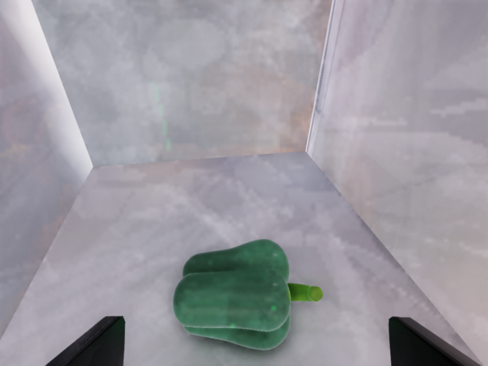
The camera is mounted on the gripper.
Question: Is the green toy pepper more than 10 cm wide, edge to edge? Answer yes or no.
Answer: no

Question: Depth estimate for the green toy pepper, please. A rough figure will do. Answer in a sentence.
Answer: That's 11 cm.

